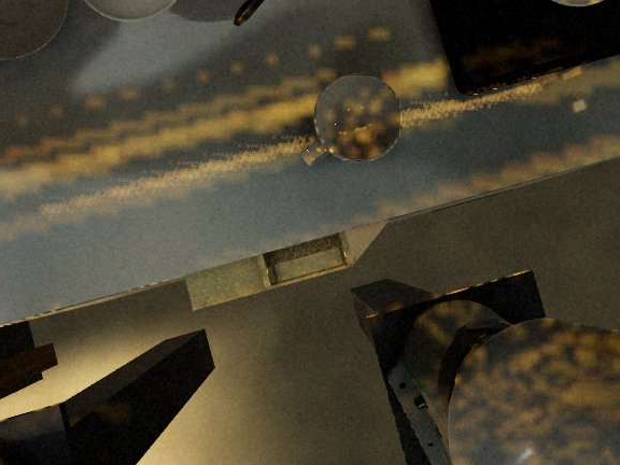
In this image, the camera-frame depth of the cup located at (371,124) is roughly 22.7 inches.
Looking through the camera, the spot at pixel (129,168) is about 23.1 inches away.
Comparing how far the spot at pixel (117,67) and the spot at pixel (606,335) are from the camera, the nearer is the spot at pixel (606,335).
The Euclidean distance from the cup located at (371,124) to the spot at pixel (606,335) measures 16.8 inches.
